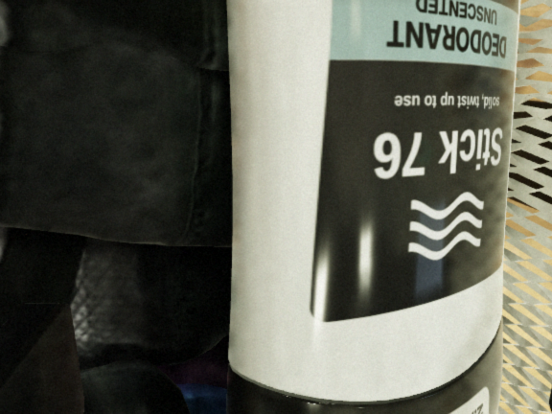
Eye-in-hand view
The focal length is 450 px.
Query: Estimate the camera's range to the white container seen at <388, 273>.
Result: around 6.7 cm
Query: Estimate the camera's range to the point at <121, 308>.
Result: around 10.2 cm
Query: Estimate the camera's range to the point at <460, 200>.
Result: around 7.2 cm
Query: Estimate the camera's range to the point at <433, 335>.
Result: around 7.4 cm
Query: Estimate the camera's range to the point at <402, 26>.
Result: around 6.1 cm
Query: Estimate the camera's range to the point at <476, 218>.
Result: around 7.6 cm
